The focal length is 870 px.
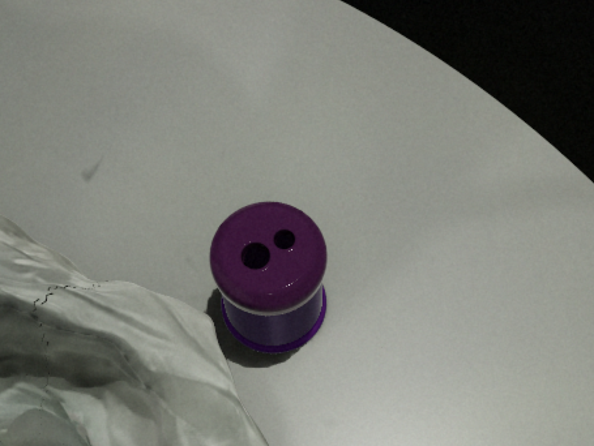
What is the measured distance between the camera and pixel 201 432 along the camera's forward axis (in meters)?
0.291

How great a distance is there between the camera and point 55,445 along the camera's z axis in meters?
0.352

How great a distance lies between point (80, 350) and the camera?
30.9 cm

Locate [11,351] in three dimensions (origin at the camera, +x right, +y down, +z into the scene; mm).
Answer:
(-106, 48, 321)

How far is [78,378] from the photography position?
1.062 ft

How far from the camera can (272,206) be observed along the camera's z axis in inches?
13.46

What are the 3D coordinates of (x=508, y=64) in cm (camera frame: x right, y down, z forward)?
(31.8, -23.8, 132.7)

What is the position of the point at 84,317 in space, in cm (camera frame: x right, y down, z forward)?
(-7.0, 3.1, 28.6)

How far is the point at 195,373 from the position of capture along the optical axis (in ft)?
0.968

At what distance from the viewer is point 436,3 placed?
1382mm

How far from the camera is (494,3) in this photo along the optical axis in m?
1.380

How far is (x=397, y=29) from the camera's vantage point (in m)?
1.361
